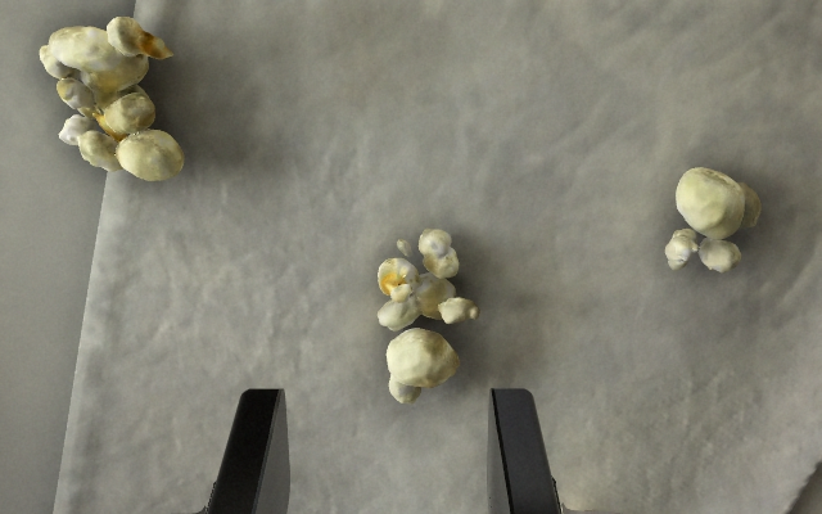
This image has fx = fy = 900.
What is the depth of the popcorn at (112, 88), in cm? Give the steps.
Actual span ≈ 2.8 cm
Edge pixels: (101, 29), (129, 172)
Span in the image = √((129 − 101)² + (172 − 29)²) = 146 px
Depth = focal length × actual span / span in the image = 900 × 2.8 / 146 = 17.3 cm
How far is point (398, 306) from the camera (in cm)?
19.9
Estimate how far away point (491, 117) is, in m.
0.186
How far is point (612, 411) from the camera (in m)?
0.218
